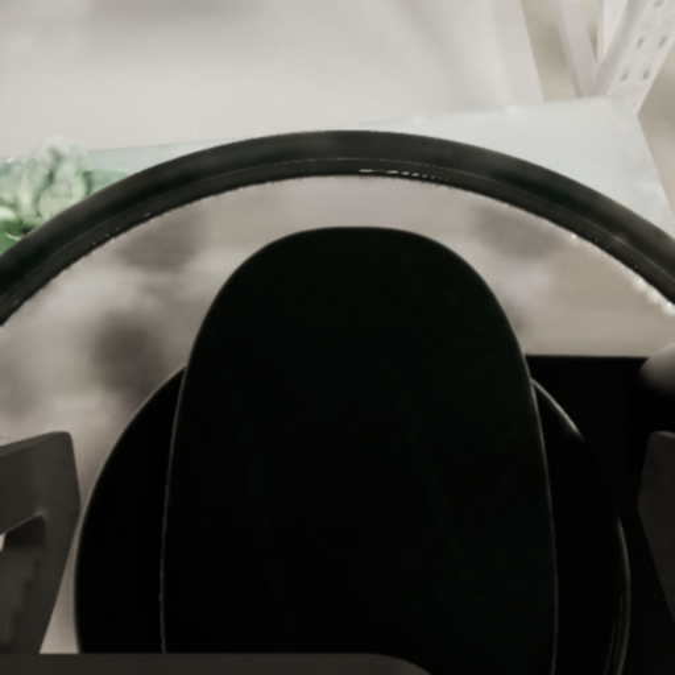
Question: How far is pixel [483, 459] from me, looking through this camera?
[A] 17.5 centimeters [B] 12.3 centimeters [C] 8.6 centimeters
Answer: B

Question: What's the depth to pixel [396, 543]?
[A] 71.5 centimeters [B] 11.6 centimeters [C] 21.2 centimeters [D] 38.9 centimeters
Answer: B

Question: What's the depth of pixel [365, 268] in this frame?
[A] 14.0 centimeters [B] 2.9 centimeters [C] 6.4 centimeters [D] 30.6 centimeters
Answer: A

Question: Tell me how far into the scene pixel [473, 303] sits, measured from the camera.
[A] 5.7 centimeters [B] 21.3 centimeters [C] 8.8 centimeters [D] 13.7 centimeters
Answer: D

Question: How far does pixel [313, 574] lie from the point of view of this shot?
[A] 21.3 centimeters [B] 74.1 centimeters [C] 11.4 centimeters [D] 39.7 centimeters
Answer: C

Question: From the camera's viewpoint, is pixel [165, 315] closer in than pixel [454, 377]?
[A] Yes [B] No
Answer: B

